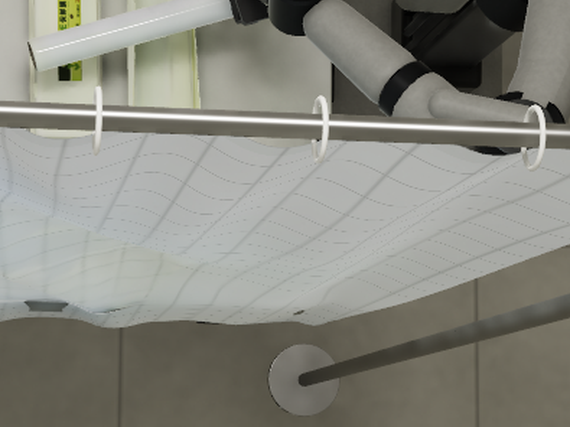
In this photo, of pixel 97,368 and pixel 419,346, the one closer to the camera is pixel 419,346.
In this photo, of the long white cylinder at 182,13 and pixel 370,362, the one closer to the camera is the long white cylinder at 182,13.
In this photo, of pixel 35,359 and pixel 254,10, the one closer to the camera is pixel 254,10.
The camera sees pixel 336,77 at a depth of 273 cm.
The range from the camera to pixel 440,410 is 288 cm.
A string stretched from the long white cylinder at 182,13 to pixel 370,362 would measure 59 cm.
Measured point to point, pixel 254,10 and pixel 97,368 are 101 cm apart.
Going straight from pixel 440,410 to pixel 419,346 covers 84 cm.
